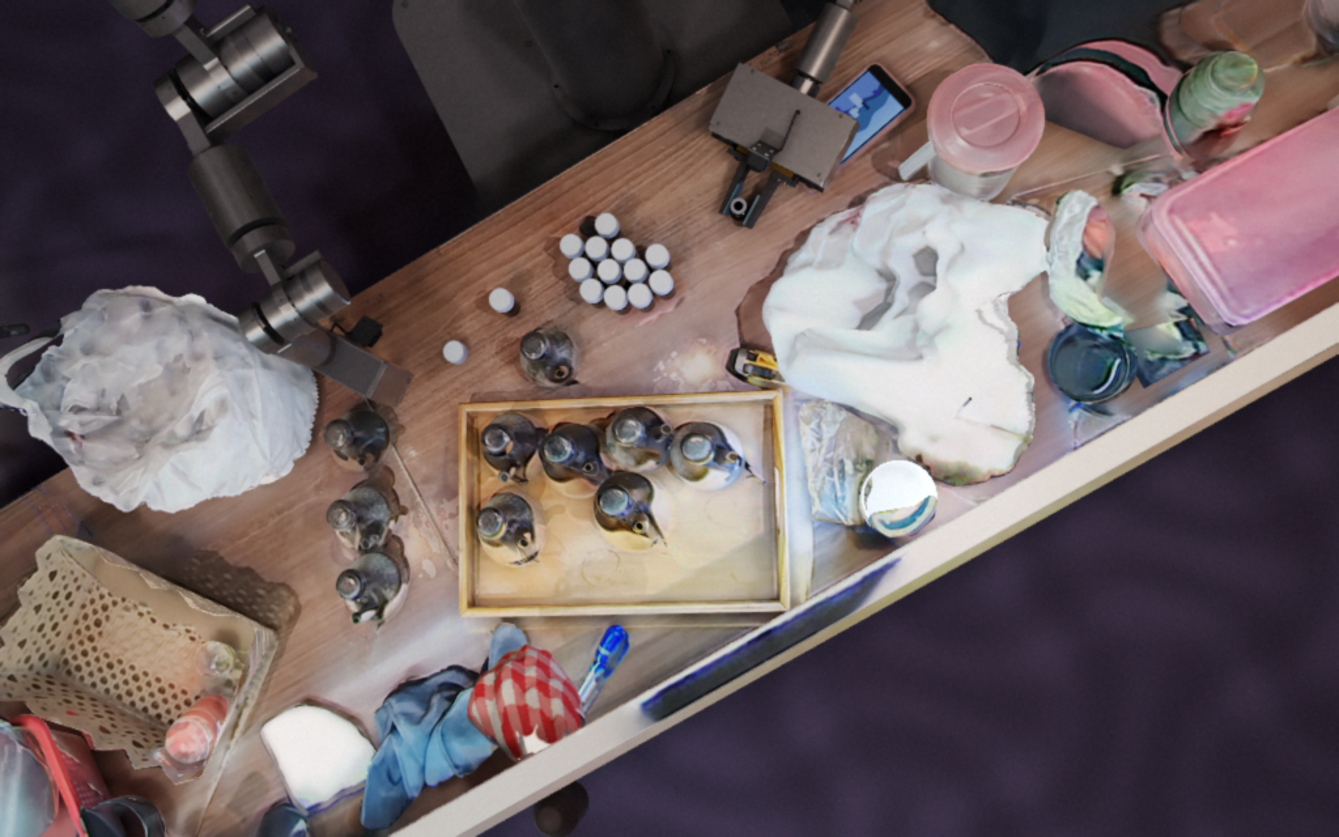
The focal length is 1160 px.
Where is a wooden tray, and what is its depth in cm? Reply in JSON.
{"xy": [735, 574], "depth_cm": 133.1}
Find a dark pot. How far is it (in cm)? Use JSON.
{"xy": [365, 594], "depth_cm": 133.9}
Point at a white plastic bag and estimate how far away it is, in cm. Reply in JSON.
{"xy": [892, 294], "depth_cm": 134.2}
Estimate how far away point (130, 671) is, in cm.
142.1
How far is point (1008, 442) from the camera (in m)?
1.27
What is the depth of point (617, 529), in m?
1.32
